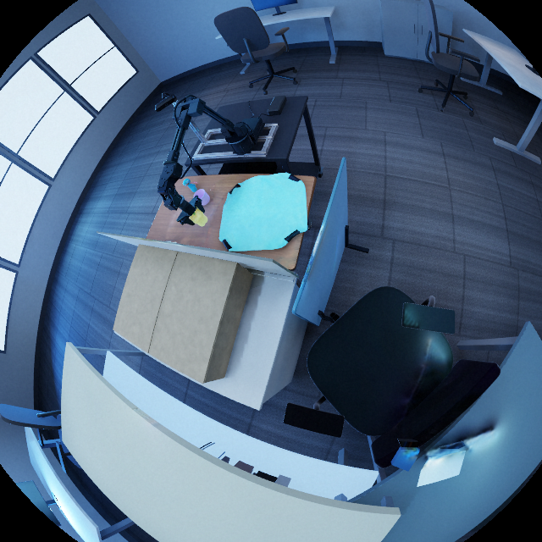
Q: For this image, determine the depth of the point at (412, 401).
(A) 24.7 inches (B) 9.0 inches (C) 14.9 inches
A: (A)
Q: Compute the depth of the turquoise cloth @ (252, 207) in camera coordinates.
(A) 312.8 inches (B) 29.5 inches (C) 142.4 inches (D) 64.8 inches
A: (B)
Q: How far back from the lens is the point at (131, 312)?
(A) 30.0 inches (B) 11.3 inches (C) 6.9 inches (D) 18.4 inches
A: (A)
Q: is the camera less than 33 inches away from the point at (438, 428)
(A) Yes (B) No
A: (A)
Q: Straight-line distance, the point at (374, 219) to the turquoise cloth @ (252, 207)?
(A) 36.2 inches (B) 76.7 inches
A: (A)
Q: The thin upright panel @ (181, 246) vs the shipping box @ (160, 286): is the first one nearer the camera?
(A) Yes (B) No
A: (A)
